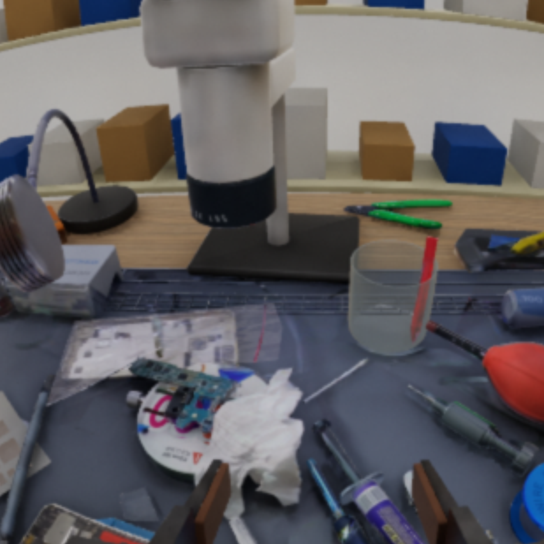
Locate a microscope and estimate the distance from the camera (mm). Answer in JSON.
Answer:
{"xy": [245, 201], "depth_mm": 303}

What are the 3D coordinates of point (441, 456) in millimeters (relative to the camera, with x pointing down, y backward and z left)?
(130, -297, -115)

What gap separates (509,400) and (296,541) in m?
0.18

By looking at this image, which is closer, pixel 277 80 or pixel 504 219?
pixel 277 80

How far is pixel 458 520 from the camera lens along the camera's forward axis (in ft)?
0.39

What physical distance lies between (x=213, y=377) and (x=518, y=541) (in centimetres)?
24.3

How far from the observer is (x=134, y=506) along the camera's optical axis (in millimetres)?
280

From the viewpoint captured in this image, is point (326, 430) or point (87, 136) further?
point (87, 136)

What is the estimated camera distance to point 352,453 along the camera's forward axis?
1.013ft

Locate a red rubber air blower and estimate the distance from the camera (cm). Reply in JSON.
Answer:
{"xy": [507, 368], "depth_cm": 30.3}

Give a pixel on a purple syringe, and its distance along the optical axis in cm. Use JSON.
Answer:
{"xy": [404, 543], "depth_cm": 23.0}

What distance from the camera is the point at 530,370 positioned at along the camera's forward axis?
290 mm

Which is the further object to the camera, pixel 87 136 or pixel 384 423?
pixel 87 136

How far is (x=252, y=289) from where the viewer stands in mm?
479

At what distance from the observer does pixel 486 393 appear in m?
0.34

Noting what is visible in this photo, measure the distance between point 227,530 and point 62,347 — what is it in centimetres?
24.4

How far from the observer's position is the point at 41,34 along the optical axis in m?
1.07

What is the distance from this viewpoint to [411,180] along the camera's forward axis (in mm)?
1190

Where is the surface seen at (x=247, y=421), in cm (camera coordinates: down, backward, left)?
(9.2, -28.1, 1.6)

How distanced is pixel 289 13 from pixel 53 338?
0.36 meters

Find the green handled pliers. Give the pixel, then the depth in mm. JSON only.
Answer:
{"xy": [428, 224], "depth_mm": 552}
